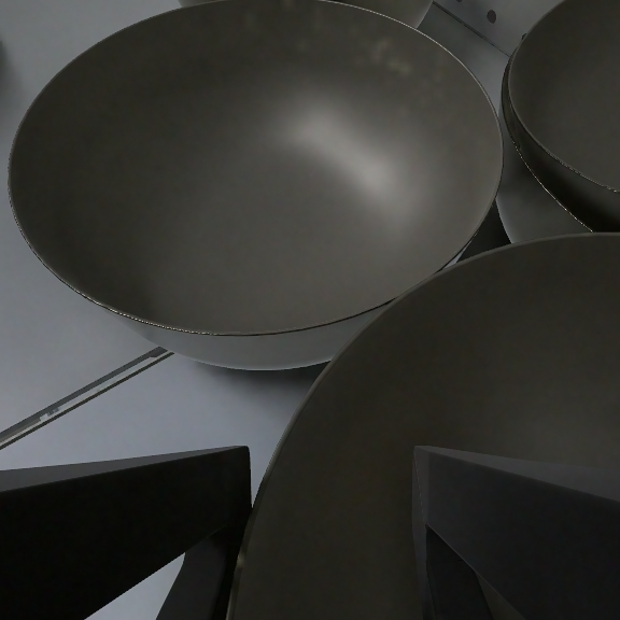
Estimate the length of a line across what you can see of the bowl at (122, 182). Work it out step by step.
Real span: about 12.7 cm
Edge pixels: (87, 299), (426, 34)
Apparent span = sqrt((426 - 87)^2 + (299 - 34)^2) = 430 px
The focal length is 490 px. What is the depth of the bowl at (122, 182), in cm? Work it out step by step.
Depth = focal length * real span / apparent span = 490 * 12.7 / 430 = 14.5 cm
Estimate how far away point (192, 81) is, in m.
0.170
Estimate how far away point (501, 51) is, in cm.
23.2
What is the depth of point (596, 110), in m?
0.169
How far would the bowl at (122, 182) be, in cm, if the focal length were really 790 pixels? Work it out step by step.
Depth = focal length * real span / apparent span = 790 * 12.7 / 430 = 23.3 cm
